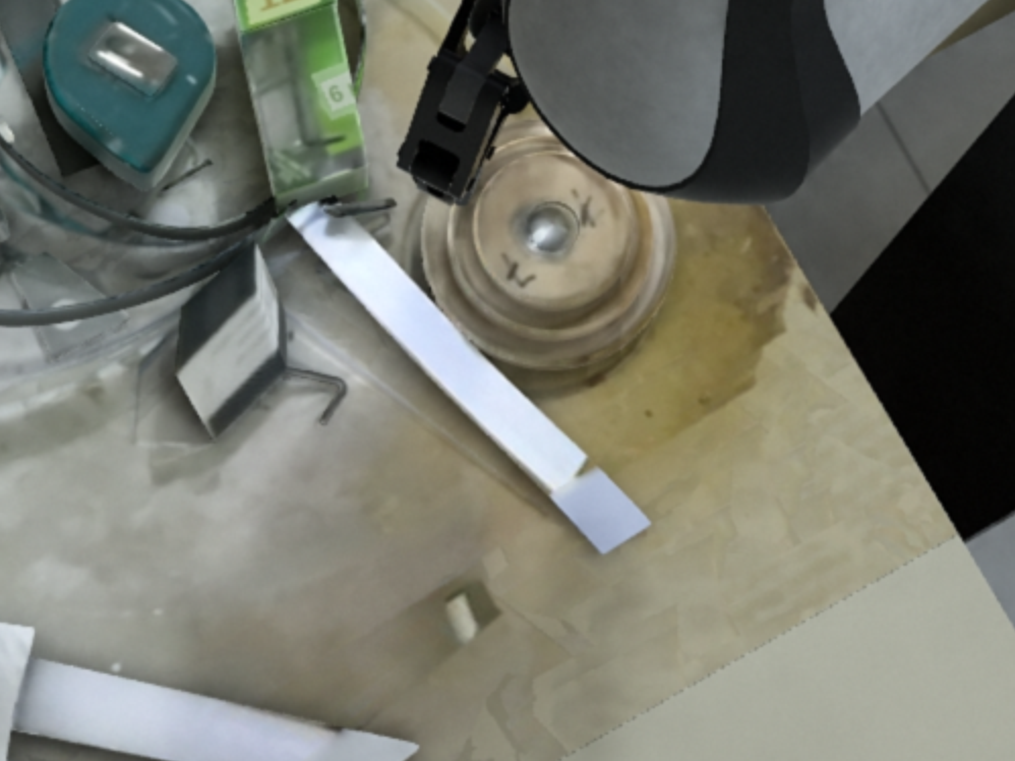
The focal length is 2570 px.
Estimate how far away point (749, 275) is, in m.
0.977
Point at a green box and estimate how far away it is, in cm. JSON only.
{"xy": [310, 35], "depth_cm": 94.8}
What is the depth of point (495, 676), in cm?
94.3
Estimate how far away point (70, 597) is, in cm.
94.3
